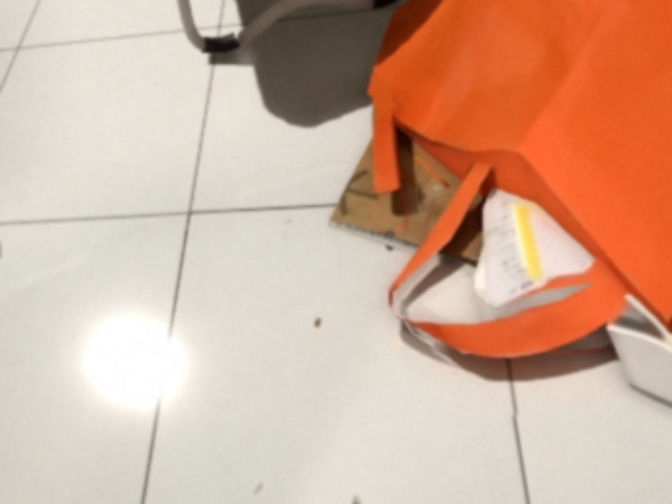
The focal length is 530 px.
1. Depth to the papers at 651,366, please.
16.4 inches
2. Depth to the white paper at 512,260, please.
18.3 inches
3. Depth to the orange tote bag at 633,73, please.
17.6 inches
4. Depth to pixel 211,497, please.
16.7 inches
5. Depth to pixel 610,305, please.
16.8 inches
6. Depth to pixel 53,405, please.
18.9 inches
